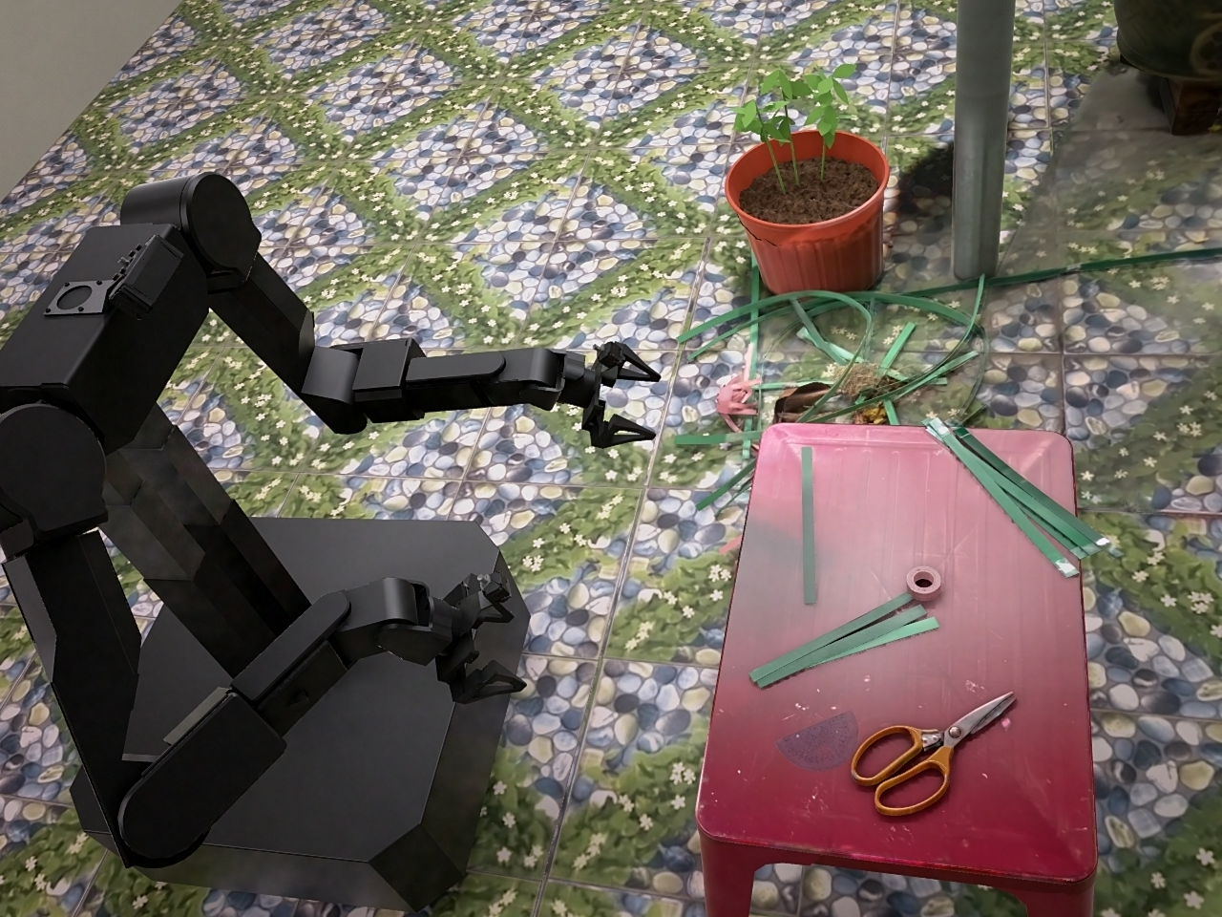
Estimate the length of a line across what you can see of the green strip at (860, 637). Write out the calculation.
Physical size: about 22.7 cm
Edge pixels: (757, 683), (924, 609)
Size in pixels = sqrt((924 - 757)^2 + (683 - 609)^2) = 183 px
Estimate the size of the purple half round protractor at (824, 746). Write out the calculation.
Physical size: about 8.9 cm
Edge pixels: (788, 761), (859, 732)
Size in pixels = sqrt((859 - 788)^2 + (761 - 732)^2) = 77 px
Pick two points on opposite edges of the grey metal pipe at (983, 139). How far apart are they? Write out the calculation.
Physical size: about 10.0 cm
Edge pixels: (953, 138), (1006, 141)
Size in pixels = sqrt((1006 - 953)^2 + (141 - 138)^2) = 53 px
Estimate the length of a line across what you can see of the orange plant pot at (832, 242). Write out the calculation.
Physical size: about 44.0 cm
Edge pixels: (803, 83), (811, 292)
Size in pixels = sqrt((811 - 803)^2 + (292 - 83)^2) = 209 px
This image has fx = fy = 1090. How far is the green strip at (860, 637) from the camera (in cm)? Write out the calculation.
Distance = focal length * physical size / size in pixels = 1090 * 22.7 / 183 = 135.2 cm
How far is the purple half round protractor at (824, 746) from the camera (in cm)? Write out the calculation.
Distance = focal length * physical size / size in pixels = 1090 * 8.9 / 77 = 126.0 cm
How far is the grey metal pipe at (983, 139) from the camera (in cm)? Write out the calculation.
Distance = focal length * physical size / size in pixels = 1090 * 10.0 / 53 = 205.7 cm
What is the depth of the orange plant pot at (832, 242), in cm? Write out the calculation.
Distance = focal length * physical size / size in pixels = 1090 * 44.0 / 209 = 229.5 cm
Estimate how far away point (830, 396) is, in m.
2.205
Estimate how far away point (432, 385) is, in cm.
155.3
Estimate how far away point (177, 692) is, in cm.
180.7
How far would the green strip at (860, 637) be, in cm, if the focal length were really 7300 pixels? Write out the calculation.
Distance = focal length * physical size / size in pixels = 7300 * 22.7 / 183 = 905.5 cm
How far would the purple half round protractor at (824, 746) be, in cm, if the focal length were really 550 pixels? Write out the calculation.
Distance = focal length * physical size / size in pixels = 550 * 8.9 / 77 = 63.6 cm
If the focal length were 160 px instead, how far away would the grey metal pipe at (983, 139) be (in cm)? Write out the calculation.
Distance = focal length * physical size / size in pixels = 160 * 10.0 / 53 = 30.2 cm
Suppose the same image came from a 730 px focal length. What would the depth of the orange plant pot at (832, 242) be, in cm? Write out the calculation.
Distance = focal length * physical size / size in pixels = 730 * 44.0 / 209 = 153.7 cm
